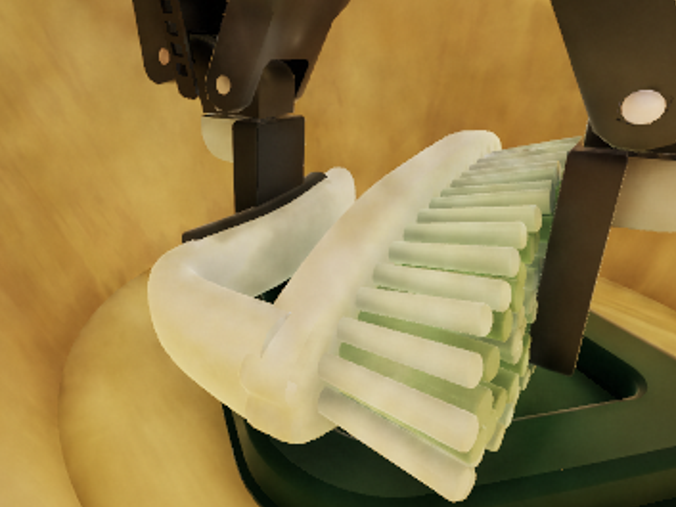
### Give me the depth of pixel (98, 502).
A: 70 millimetres
B: 34 millimetres
C: 49 millimetres
A

### Let me know the depth of pixel (146, 502).
A: 47 millimetres
B: 72 millimetres
C: 31 millimetres
D: 21 millimetres
B

### Camera-to-pixel (609, 337) range?
A: 115 millimetres
B: 337 millimetres
C: 197 millimetres
A

### What depth does the camera see pixel (108, 243) at?
A: 61 millimetres
B: 132 millimetres
B

